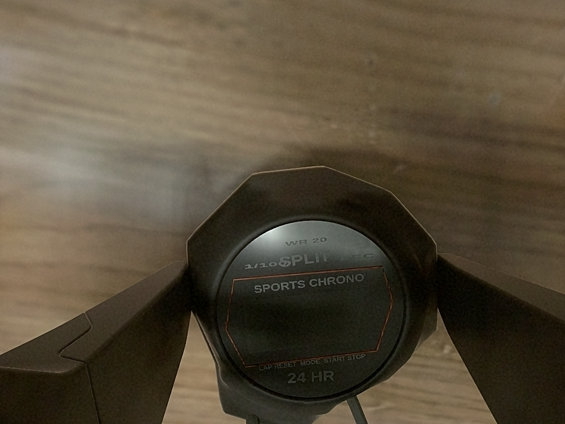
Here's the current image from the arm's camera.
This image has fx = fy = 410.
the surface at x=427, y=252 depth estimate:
10 cm
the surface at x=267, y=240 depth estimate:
10 cm
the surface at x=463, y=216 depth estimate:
15 cm
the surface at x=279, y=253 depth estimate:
10 cm
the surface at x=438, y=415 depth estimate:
16 cm
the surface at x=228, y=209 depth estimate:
10 cm
